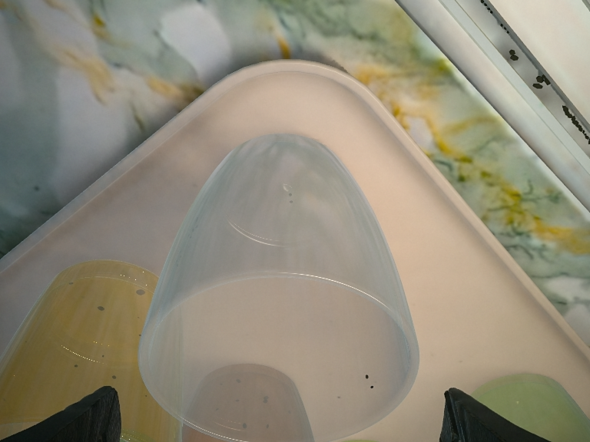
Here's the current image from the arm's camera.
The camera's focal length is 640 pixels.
camera to the spot at x=21, y=175 distance pls
Reply in plain English.
Answer: 0.229 m from the camera.
The spot at x=53, y=75 and the spot at x=467, y=264: which of them is farther from the lens? Reply in plain English.
Answer: Farther: the spot at x=467, y=264
Let me know the depth of the spot at x=44, y=11. Reply in plain English.
Answer: Roughly 0.191 m.
please estimate depth for the spot at x=290, y=32
Reply in plain English.
Answer: The depth is 0.195 m.
Quick check: how far is the clear glass near x=290, y=358 from the spot at x=53, y=75? Reply in plain English.
Answer: Around 0.119 m.
